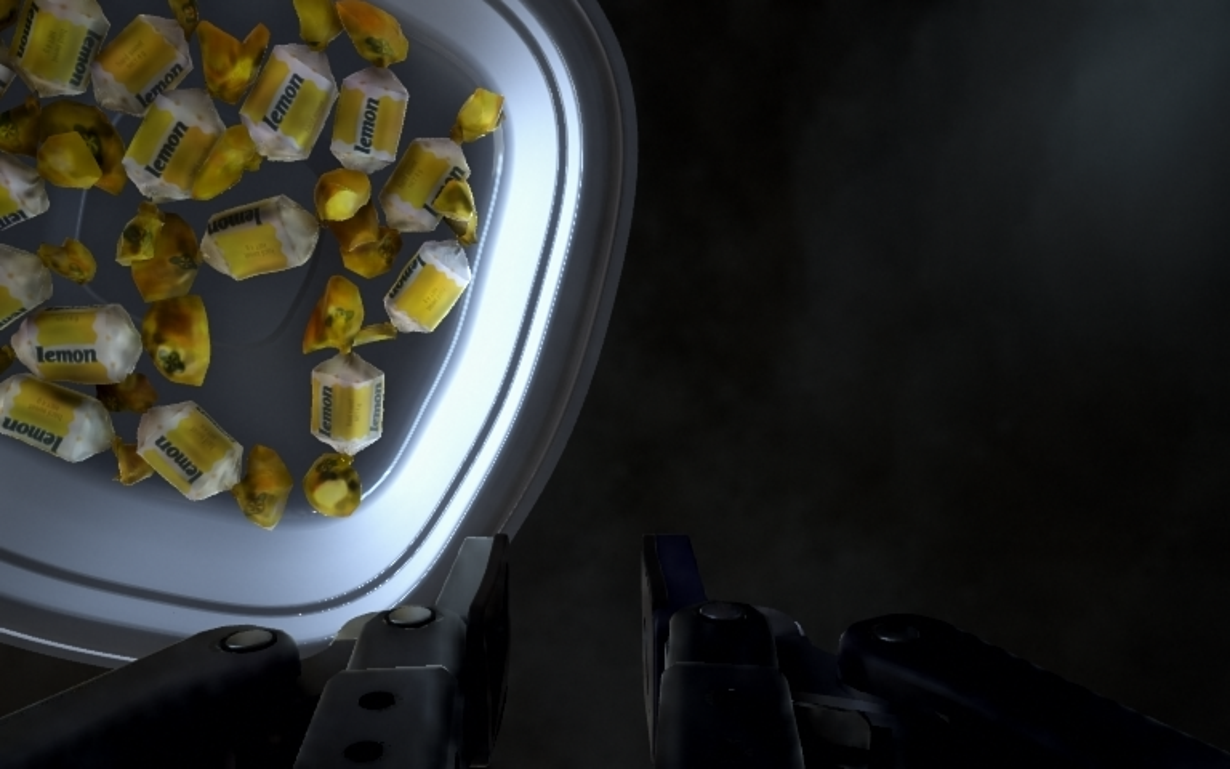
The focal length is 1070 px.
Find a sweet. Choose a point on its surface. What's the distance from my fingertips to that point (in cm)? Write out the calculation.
Where the fingertips would meet: pixel (577, 594), depth ≈ 16.9 cm
Sweet: pixel (345, 394), depth ≈ 25.4 cm
Forward = object depth - fingertip depth = 25.4 - 16.9 = 8.5 cm
Right of the fingertips ≈ -5.8 cm
Down from the fingertips ≈ -3.1 cm
Straight-line distance = √(forward² + right² + down²) = √(8.5² + (-5.8)² + (-3.1)²) = 10.7 cm
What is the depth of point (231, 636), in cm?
11.6
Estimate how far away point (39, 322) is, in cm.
24.2
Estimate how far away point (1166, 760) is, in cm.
9.1
